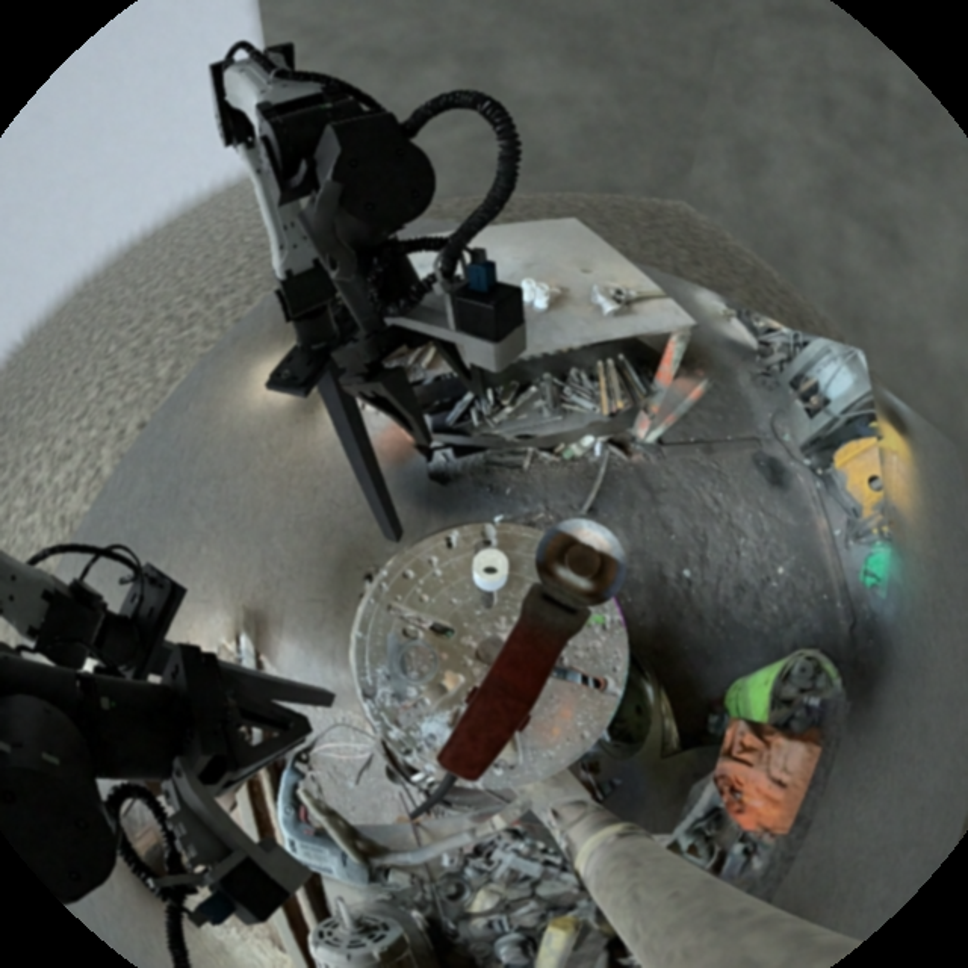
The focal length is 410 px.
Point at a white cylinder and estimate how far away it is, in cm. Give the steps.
Position in the image: (487, 569)
Endpoints: (490, 549), (490, 591)
Size in pixels = 591 - 549 = 42 px
Physical size ≈ 4.2 cm
Depth = focal length · physical size / size in pixels = 410 · 4.2 / 42 = 41.0 cm
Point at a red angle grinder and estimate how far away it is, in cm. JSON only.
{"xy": [575, 578], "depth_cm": 34.2}
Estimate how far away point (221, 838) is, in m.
0.12
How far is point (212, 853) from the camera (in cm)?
10.7
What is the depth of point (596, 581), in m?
0.34
